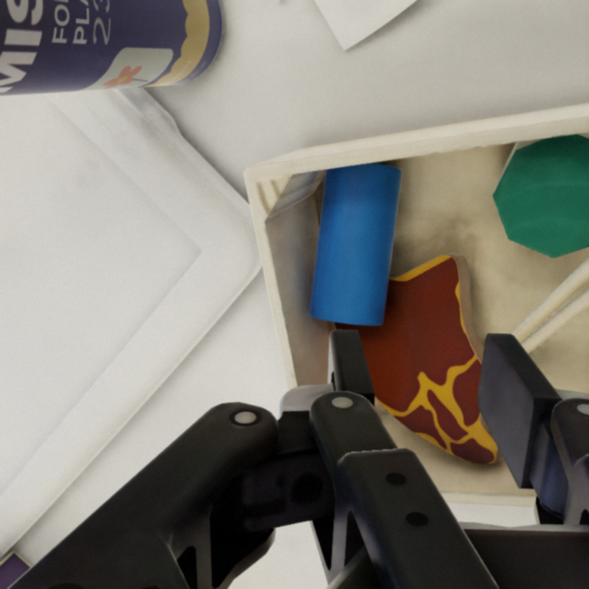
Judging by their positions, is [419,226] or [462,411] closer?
[462,411]

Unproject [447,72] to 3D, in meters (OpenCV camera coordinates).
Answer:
(0.059, -0.086, 0.253)

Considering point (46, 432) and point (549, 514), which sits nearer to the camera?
point (549, 514)

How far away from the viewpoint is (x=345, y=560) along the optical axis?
10.1 cm

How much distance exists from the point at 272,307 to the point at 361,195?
5.4 cm

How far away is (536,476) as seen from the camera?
0.435ft

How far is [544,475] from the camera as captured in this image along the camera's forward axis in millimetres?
128

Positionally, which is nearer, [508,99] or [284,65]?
[508,99]

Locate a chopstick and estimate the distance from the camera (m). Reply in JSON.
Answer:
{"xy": [557, 295], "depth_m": 0.218}

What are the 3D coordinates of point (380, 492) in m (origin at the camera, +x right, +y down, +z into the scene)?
(0.012, 0.028, 0.091)

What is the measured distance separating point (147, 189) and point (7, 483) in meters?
0.227

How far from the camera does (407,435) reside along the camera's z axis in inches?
11.18

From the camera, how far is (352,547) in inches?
3.95

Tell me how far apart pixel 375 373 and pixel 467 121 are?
0.109 meters

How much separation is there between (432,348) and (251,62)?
142 millimetres

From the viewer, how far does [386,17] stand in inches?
9.79

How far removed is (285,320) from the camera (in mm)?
240

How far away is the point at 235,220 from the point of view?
0.945 ft

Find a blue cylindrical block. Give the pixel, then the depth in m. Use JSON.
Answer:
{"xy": [363, 262], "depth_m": 0.245}
